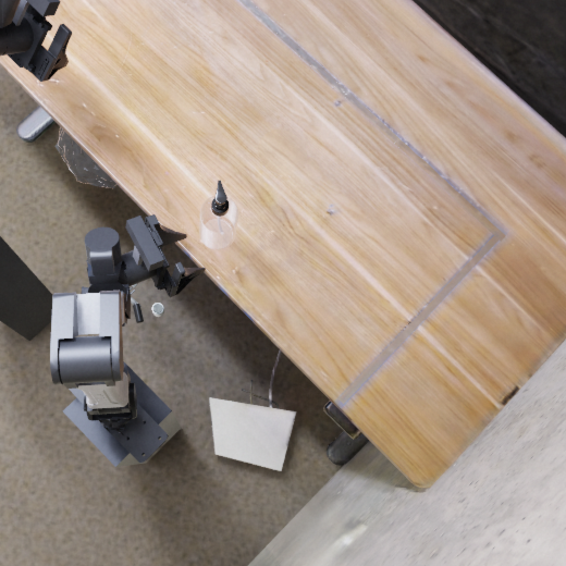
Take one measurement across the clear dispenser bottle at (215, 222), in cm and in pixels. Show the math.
Actual size: about 6.7 cm
Edge pixels: (199, 222), (237, 224)
Size in the image = sqrt((237 - 199)^2 + (224 - 222)^2) = 38 px
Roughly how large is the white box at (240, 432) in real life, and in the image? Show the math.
Actual size: about 22.2 cm
Edge pixels: (212, 428), (289, 441)
Size in the image = sqrt((289 - 212)^2 + (441 - 428)^2) = 78 px
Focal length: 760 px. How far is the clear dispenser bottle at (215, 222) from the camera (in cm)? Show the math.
Distance from the camera = focal length * actual size / size in the image = 760 * 6.7 / 38 = 134.0 cm
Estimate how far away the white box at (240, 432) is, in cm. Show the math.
Distance from the camera = focal length * actual size / size in the image = 760 * 22.2 / 78 = 216.3 cm
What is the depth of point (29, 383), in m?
2.238
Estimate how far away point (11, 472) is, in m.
2.175
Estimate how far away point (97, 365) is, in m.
0.998
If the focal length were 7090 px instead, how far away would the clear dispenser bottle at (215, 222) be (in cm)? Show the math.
Distance from the camera = focal length * actual size / size in the image = 7090 * 6.7 / 38 = 1250.1 cm
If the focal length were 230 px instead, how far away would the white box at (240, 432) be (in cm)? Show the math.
Distance from the camera = focal length * actual size / size in the image = 230 * 22.2 / 78 = 65.5 cm
